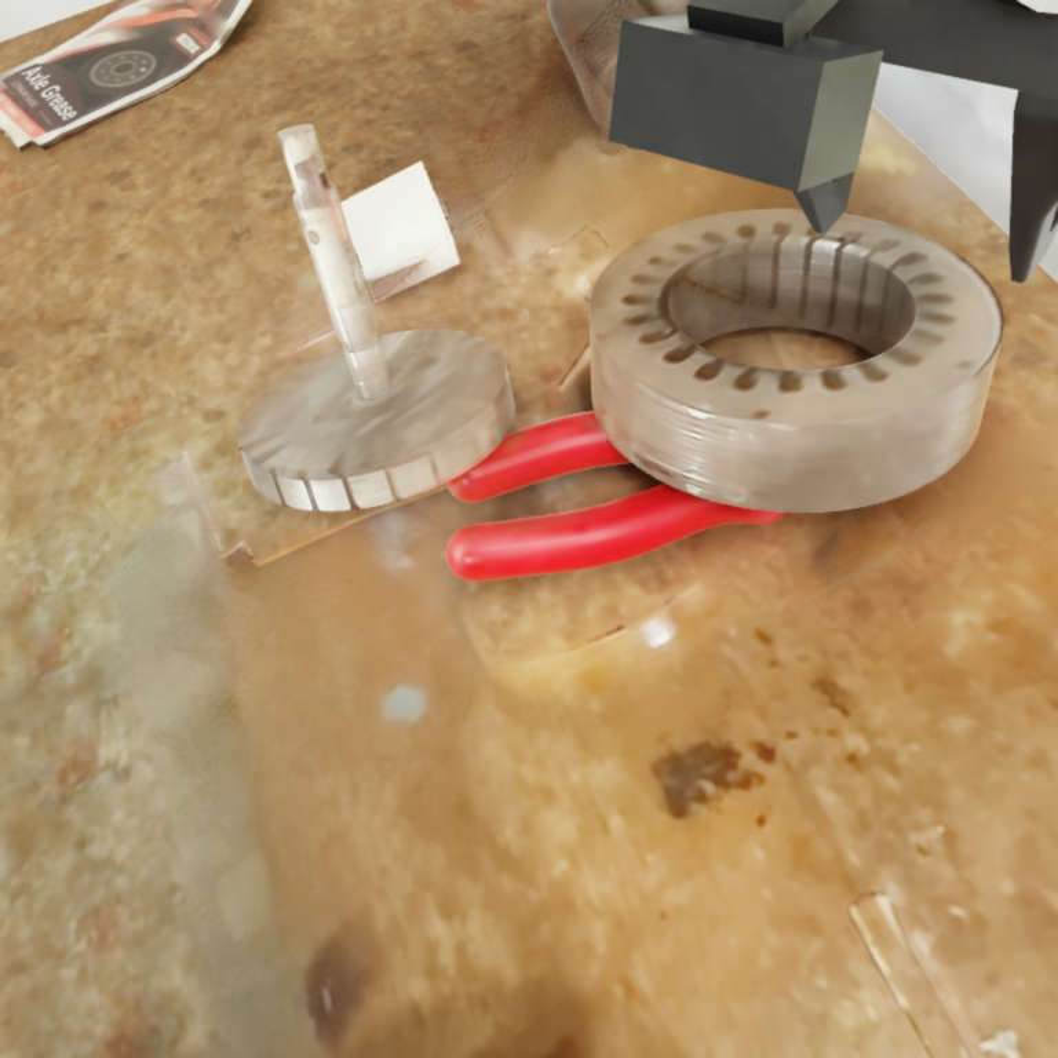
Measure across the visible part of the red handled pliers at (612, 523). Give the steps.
Actual size ~ 2.0 cm
Edge pixels: (608, 502), (621, 561)
Apparent size = sqrt((621 - 608)**2 + (561 - 502)**2) = 60 px
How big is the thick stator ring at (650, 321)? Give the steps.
Actual size ~ 12.6 cm
Edge pixels: (591, 360), (996, 360)
Apparent size = 996 - 591 = 405 px
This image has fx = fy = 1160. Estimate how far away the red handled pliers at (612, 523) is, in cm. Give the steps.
Distance = focal length * actual size / apparent size = 1160 * 2.0 / 60 = 38.7 cm
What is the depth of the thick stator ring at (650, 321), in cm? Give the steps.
Distance = focal length * actual size / apparent size = 1160 * 12.6 / 405 = 36.1 cm
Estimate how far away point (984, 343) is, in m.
0.369
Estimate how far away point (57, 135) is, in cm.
65.4
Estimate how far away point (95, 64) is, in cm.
69.4
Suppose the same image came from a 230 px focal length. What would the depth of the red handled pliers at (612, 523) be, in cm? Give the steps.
Distance = focal length * actual size / apparent size = 230 * 2.0 / 60 = 7.7 cm
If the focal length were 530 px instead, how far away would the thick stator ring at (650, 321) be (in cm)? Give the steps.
Distance = focal length * actual size / apparent size = 530 * 12.6 / 405 = 16.5 cm
